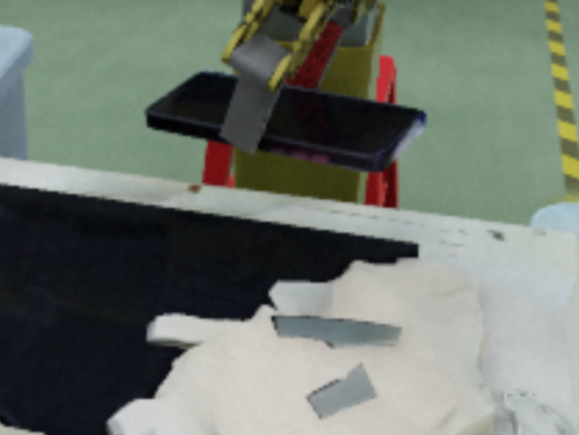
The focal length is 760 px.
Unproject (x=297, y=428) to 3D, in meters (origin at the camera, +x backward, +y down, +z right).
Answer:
(-0.368, 0.103, 0.003)

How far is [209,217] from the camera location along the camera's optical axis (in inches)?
21.33

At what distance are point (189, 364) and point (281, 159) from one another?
1.490ft

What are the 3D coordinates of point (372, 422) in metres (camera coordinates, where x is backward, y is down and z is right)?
(-0.374, 0.101, 0.039)

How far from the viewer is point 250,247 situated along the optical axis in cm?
51.4

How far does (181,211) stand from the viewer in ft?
1.793

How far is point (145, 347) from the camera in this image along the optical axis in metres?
0.433

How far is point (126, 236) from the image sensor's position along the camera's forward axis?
0.520m

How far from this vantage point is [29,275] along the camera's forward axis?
0.482 metres

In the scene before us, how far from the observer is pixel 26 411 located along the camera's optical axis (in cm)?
39.0

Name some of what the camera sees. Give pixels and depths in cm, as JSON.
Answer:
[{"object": "black phone", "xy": [333, 131], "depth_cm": 45.1}]

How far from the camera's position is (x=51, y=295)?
0.467 metres
